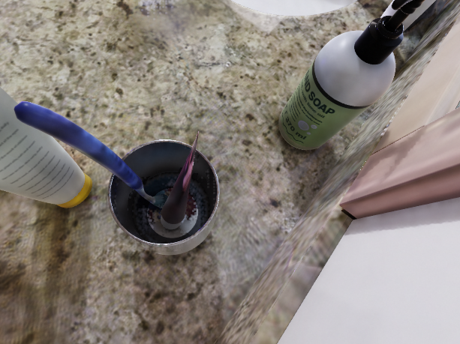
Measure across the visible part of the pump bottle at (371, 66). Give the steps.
Real size ≈ 5.9 cm
Edge pixels: (344, 33), (388, 87)
Apparent size = √((388 - 344)² + (87 - 33)²) = 70 px
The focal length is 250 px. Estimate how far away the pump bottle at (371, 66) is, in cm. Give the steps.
Distance from the camera = focal length · real size / apparent size = 250 · 5.9 / 70 = 21.1 cm
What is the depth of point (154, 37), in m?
0.346
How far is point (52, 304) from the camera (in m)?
0.252
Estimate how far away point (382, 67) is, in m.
0.202
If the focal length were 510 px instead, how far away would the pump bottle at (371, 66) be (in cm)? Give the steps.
Distance from the camera = focal length · real size / apparent size = 510 · 5.9 / 70 = 43.0 cm
